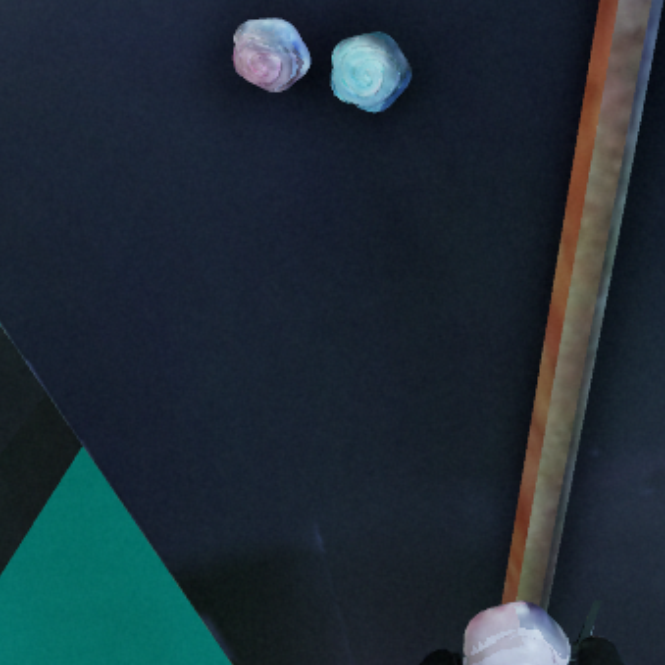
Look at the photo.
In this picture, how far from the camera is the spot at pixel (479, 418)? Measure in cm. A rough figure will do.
~15 centimetres
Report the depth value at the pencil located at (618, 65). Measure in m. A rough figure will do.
~0.11 metres
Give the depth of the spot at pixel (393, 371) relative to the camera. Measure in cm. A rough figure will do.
~15 centimetres
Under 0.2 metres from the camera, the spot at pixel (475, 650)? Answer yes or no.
yes
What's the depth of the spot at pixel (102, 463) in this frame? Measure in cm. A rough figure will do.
~17 centimetres
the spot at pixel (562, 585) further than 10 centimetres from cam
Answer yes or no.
yes
